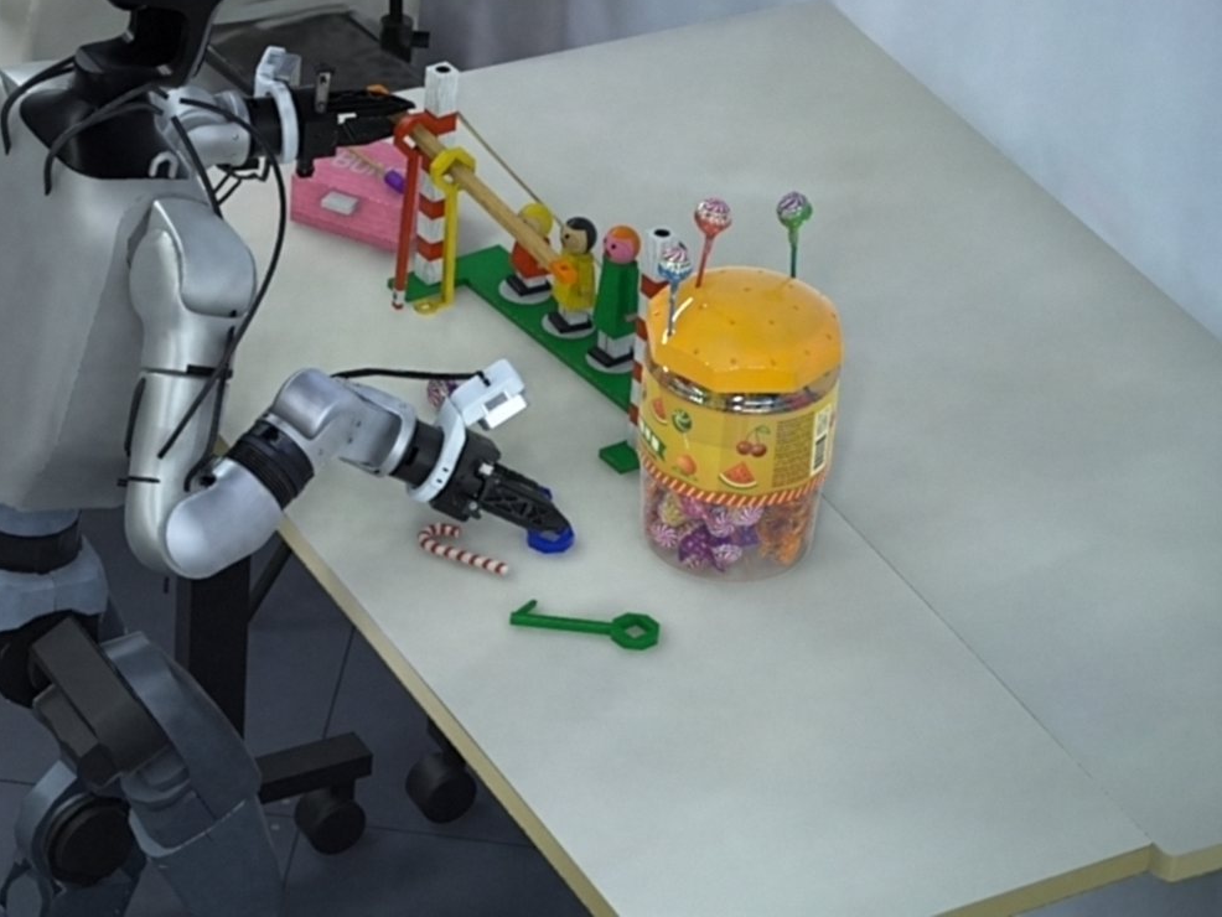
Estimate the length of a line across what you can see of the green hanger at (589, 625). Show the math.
Real size: about 11.3 cm
Opposite edges: (510, 615), (659, 634)
Size in pixels = sqrt((659 - 510)^2 + (634 - 615)^2) = 150 px
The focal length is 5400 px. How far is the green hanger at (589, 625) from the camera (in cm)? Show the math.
Distance = focal length * real size / size in pixels = 5400 * 11.3 / 150 = 406.8 cm
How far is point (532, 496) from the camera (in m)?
4.07
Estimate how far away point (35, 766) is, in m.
5.24
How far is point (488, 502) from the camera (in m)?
4.06
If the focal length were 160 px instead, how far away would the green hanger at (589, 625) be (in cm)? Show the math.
Distance = focal length * real size / size in pixels = 160 * 11.3 / 150 = 12.1 cm
